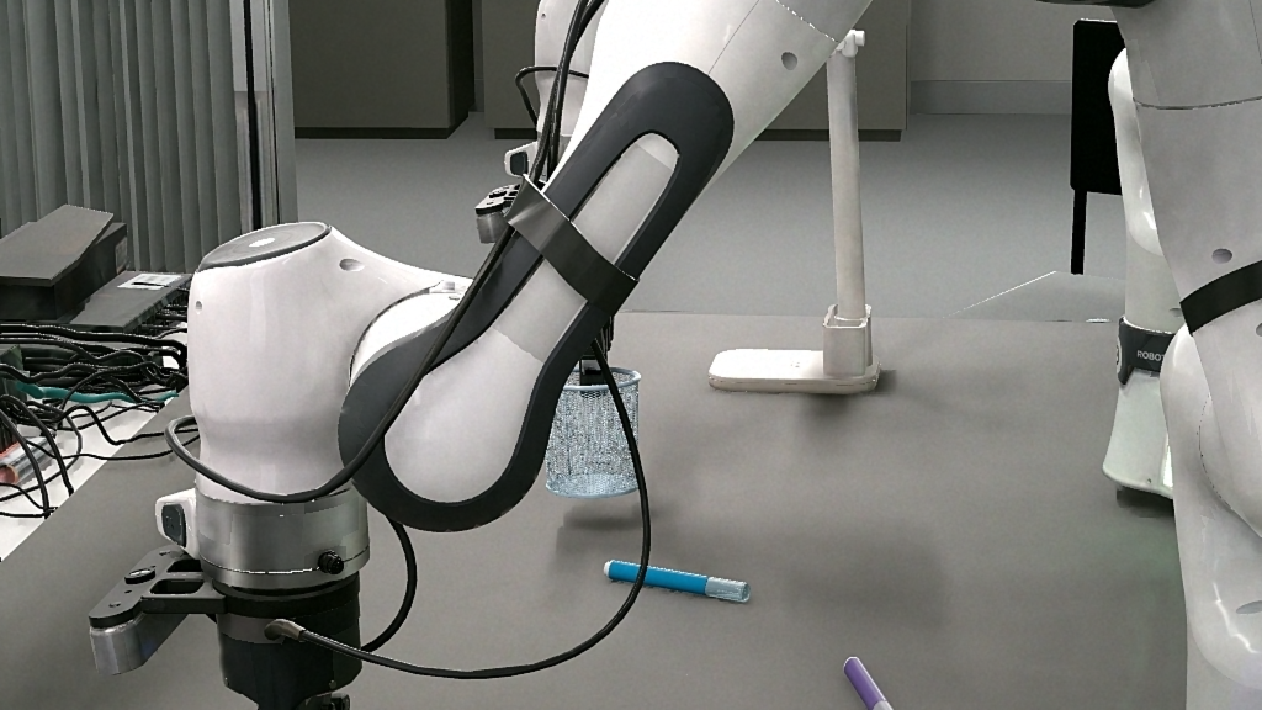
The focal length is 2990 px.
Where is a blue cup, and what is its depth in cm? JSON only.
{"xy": [611, 487], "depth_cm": 259.1}
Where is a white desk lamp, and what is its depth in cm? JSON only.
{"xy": [854, 369], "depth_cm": 302.2}
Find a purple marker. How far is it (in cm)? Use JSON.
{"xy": [852, 672], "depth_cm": 222.0}
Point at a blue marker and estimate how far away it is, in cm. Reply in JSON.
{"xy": [658, 576], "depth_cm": 244.3}
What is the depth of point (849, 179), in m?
3.016
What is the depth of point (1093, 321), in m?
3.304
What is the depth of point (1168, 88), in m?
1.487
